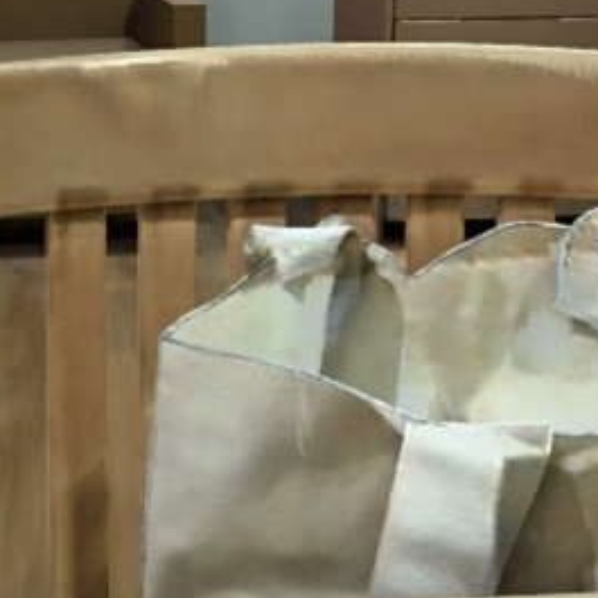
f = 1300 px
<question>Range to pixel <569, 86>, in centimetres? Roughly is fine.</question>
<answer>64</answer>
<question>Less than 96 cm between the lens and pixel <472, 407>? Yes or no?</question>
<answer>Yes</answer>
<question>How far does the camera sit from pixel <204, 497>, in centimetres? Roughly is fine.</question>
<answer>45</answer>
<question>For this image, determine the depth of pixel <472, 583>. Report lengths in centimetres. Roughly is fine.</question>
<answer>40</answer>
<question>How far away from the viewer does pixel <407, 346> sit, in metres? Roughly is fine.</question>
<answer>0.60</answer>
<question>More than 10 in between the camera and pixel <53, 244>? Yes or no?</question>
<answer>Yes</answer>
